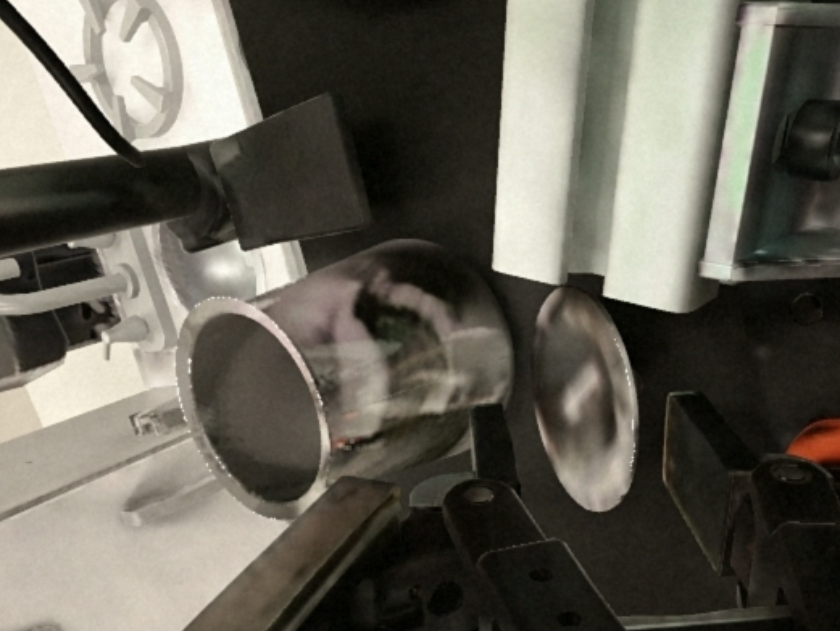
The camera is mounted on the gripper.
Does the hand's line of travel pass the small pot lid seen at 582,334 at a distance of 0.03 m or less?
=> yes
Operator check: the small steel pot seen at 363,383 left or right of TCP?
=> left
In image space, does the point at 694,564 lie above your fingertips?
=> no
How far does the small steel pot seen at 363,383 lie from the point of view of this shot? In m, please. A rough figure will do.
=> about 0.18 m
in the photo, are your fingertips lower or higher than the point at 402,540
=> higher
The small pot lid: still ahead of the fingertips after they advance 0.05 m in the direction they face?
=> no
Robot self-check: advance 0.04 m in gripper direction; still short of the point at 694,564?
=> no
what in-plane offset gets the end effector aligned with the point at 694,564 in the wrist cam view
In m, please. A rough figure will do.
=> right 0.03 m; down 0.04 m
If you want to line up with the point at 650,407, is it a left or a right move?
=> right
